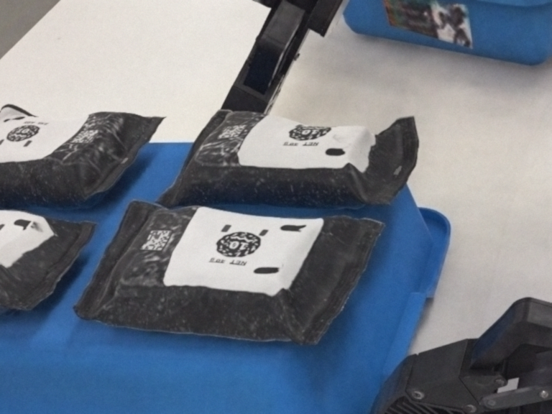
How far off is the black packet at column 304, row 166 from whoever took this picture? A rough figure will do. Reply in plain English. The depth is 58 cm.
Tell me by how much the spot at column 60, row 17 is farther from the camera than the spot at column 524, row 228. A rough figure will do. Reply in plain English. Around 42 cm, I think.
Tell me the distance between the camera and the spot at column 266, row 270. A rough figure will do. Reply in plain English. That's 50 cm.
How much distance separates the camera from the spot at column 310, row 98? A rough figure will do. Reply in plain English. Depth: 88 cm.
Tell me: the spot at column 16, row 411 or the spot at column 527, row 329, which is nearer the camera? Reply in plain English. Going with the spot at column 527, row 329.
